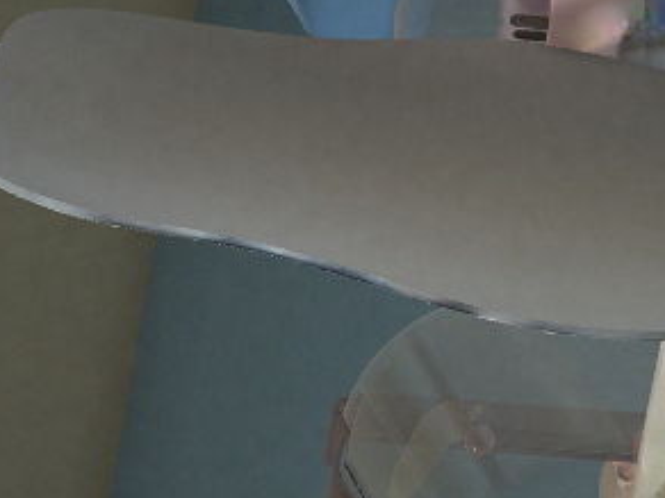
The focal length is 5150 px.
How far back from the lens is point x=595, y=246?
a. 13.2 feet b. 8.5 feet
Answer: b
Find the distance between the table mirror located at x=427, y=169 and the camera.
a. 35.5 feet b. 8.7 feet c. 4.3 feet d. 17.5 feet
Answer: b
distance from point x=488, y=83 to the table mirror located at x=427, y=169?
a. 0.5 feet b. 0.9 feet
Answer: a
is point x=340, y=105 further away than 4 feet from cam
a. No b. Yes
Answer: b
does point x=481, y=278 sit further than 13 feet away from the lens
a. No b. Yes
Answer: a
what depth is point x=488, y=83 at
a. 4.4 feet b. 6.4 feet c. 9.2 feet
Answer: c
